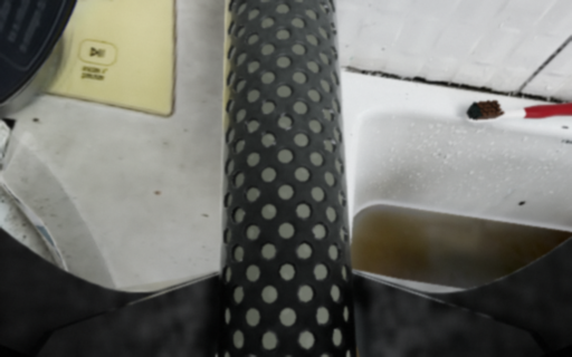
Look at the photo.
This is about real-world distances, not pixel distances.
The straight-line distance between the point at (238, 172) and the point at (39, 166) is 17.2 cm.
The point at (1, 166) is at a depth of 22.0 cm.
The point at (116, 150) and the point at (501, 247) sit about 49.8 cm from each other.
The point at (238, 172) has a depth from the camera of 10.5 cm.
Checking the point at (116, 150) against the point at (501, 247), the farther from the camera turns out to be the point at (501, 247).
Measured from the camera, the point at (241, 320) is 9.0 cm away.
The estimated distance from the point at (1, 166) to the point at (402, 334) is 26.8 cm.
